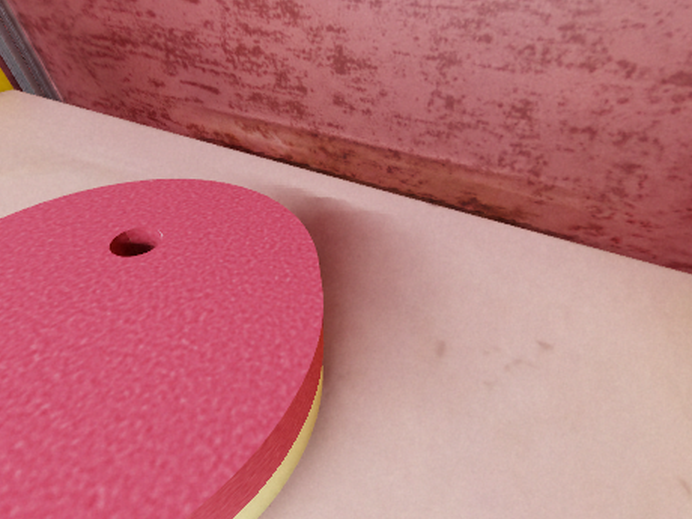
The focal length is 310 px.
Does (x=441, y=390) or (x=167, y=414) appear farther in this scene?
(x=441, y=390)

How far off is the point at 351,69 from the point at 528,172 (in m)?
0.198

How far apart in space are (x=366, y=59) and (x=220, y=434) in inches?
13.07

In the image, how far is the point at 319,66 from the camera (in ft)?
1.061

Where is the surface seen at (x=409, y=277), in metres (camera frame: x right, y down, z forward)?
(0.028, 0.008, 0.132)

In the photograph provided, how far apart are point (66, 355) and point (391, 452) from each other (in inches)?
3.07

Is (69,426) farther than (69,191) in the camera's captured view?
No

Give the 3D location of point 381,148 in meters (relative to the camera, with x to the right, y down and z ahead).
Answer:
(0.040, -0.122, 0.348)

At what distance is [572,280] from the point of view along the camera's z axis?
0.135 meters

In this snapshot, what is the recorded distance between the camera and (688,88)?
0.724 ft

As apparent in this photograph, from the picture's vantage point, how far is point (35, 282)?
74mm

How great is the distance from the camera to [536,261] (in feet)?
0.470

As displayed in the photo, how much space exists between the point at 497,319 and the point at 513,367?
20mm

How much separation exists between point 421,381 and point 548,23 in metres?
0.280

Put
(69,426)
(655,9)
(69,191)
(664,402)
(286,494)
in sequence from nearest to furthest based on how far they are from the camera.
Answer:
(69,426) → (286,494) → (664,402) → (69,191) → (655,9)

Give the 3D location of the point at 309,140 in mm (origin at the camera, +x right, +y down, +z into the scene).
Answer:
(-43, -143, 383)

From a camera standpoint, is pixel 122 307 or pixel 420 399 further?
pixel 420 399

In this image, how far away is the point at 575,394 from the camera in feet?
0.318

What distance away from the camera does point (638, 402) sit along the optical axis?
0.315 feet

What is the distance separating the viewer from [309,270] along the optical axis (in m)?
0.081

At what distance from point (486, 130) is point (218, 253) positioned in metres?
0.291

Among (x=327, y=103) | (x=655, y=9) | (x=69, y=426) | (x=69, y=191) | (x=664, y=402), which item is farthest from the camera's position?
(x=327, y=103)

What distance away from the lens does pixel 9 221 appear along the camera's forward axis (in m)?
0.089
